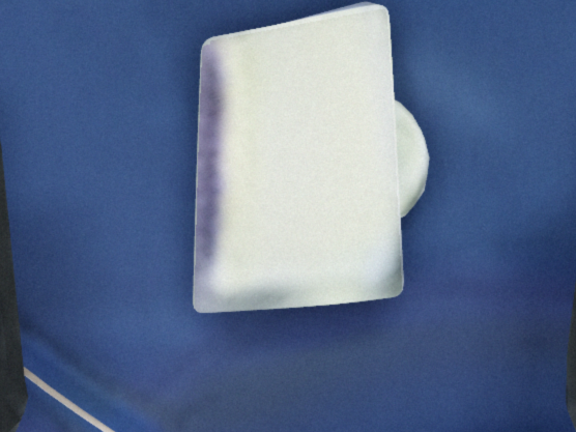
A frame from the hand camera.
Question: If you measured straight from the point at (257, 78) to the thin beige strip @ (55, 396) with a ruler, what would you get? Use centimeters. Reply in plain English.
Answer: Taking depth into account, the point at (257, 78) and the thin beige strip @ (55, 396) are 4.1 cm apart.

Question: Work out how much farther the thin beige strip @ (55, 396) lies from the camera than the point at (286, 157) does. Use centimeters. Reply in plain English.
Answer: The front-to-back separation from the point at (286, 157) back to the thin beige strip @ (55, 396) is 2.1 cm.

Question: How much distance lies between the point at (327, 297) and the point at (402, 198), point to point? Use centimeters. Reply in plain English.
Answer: As the crow flies, the point at (327, 297) to the point at (402, 198) is 1.1 cm.

